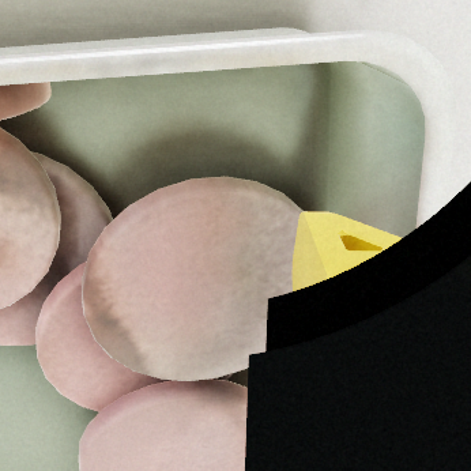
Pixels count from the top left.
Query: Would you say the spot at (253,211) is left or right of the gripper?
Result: right
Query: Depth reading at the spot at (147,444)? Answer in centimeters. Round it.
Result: around 22 cm
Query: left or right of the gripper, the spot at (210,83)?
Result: right
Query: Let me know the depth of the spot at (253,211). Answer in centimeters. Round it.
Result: around 18 cm
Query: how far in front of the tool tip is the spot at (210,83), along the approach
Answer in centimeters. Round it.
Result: around 7 cm
